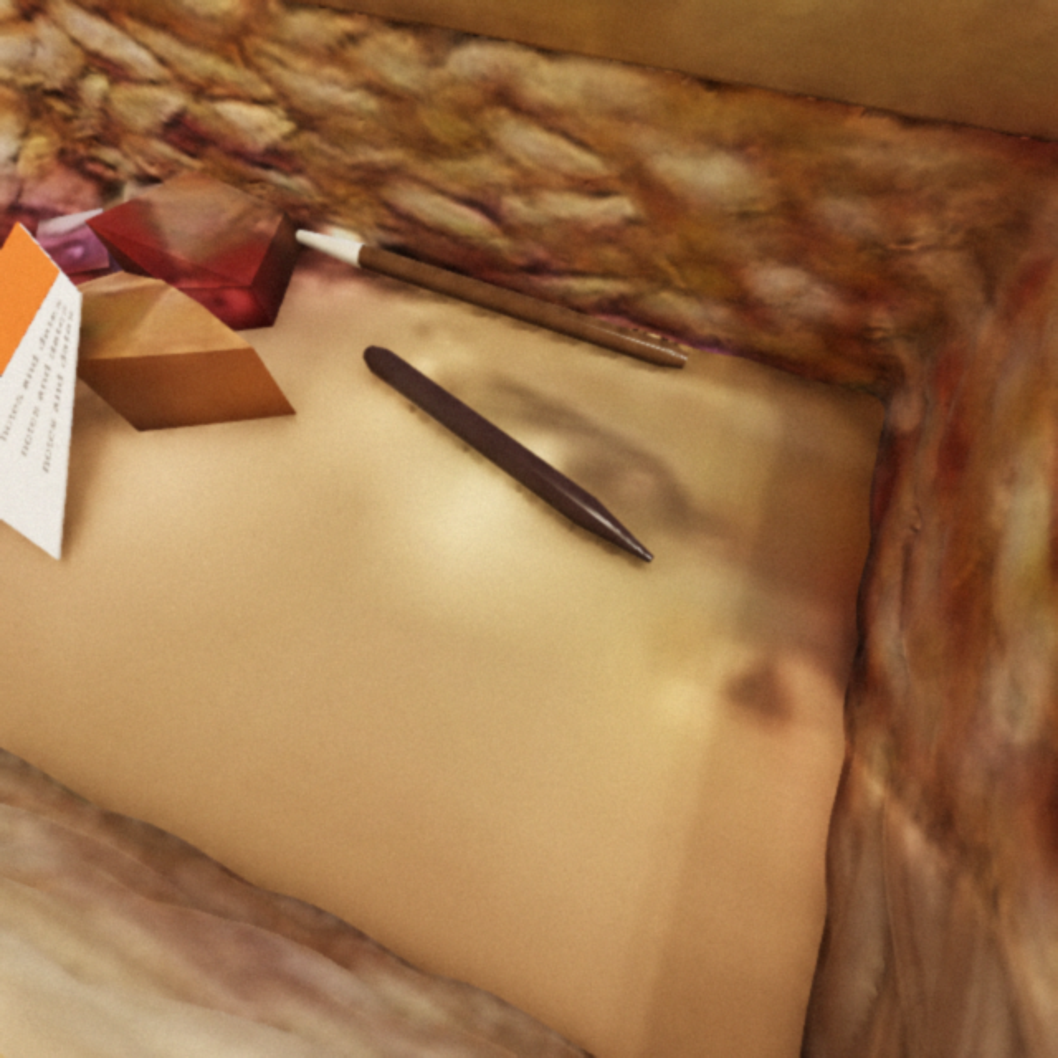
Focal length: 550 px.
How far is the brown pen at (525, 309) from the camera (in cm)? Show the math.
Actual size ≈ 13.6 cm
Edge pixels: (295, 236), (686, 361)
Size in pixels = √((686 − 295)² + (361 − 236)²) = 410 px
Depth = focal length × actual size ÷ size in pixels = 550 × 13.6 ÷ 410 = 18.2 cm
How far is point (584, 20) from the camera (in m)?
0.112
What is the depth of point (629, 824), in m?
0.112
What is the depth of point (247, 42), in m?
0.140
